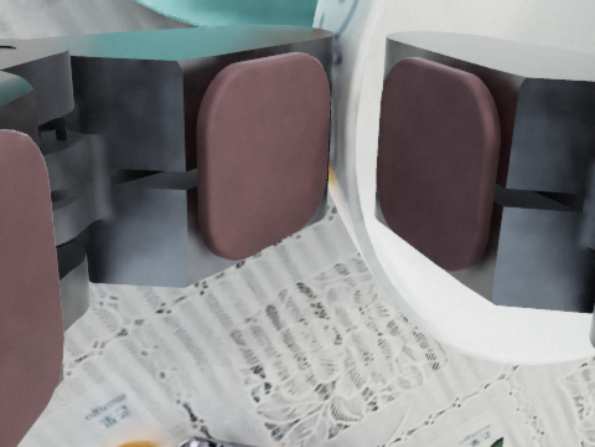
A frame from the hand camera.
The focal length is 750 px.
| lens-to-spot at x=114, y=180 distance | 10.5 cm |
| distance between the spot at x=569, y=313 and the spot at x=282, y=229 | 9.5 cm |
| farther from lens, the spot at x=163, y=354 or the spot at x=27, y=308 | The spot at x=163, y=354 |
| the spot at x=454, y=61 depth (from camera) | 10.9 cm |
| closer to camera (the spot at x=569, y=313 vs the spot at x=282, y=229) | The spot at x=282, y=229 |
